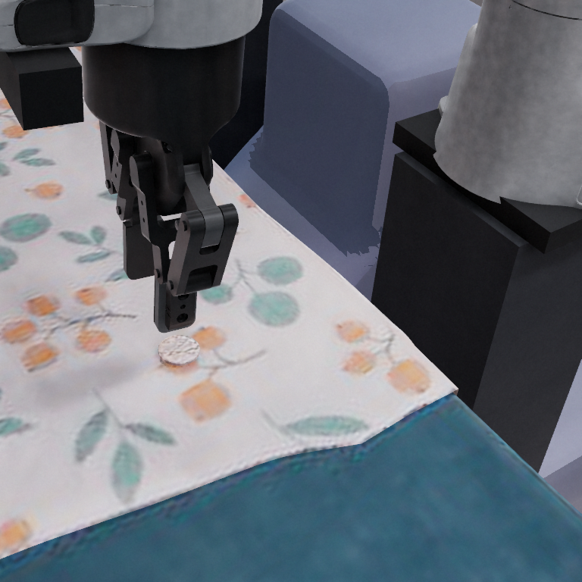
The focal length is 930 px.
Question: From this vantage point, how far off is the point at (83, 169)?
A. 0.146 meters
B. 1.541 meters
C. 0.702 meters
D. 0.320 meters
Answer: C. 0.702 meters

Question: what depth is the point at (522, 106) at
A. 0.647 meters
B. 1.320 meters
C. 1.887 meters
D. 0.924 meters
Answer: A. 0.647 meters

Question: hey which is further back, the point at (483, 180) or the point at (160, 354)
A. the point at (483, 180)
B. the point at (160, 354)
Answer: A. the point at (483, 180)

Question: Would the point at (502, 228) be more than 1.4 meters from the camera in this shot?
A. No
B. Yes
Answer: A. No

